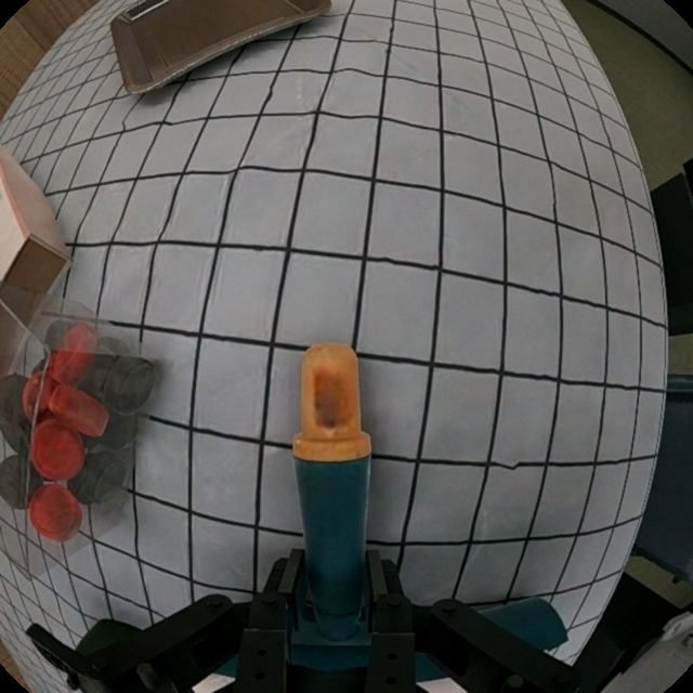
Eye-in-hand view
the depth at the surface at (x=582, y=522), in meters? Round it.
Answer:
0.14 m
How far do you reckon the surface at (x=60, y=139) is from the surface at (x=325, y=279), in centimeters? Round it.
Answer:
29 cm
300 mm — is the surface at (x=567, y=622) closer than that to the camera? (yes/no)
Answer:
yes
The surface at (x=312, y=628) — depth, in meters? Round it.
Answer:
0.11 m
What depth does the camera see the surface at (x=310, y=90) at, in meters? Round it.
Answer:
0.16 m
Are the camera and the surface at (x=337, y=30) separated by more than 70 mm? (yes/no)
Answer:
yes
